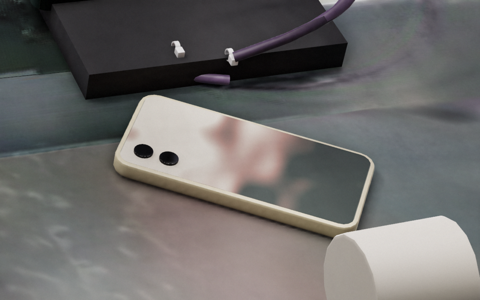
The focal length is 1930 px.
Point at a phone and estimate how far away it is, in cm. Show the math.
Position in the image: (267, 158)
Edge pixels: (125, 131), (365, 200)
Apparent size = √((365 − 125)² + (200 − 131)²) = 250 px
Physical size ≈ 15.2 cm
Distance from the camera = focal length × physical size ÷ apparent size = 1930 × 15.2 ÷ 250 = 117.3 cm
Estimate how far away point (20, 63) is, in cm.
122.8
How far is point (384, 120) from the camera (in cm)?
124.5
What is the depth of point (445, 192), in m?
1.201
